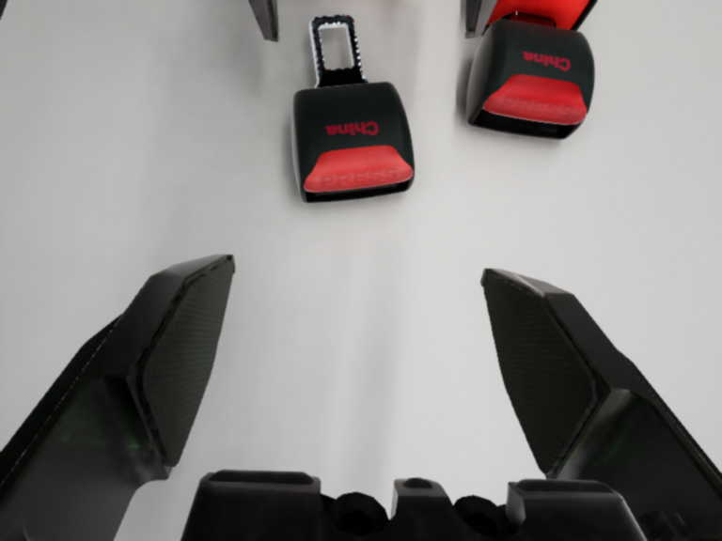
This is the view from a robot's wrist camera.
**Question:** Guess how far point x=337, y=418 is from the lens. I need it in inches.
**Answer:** 6.5 in.

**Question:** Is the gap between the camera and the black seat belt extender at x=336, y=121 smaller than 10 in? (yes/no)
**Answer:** Yes.

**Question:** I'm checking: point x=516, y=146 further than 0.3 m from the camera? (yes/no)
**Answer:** No.

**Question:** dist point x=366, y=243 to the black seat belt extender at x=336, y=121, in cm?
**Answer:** 5.5 cm.

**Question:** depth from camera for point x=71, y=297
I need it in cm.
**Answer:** 16.6 cm.

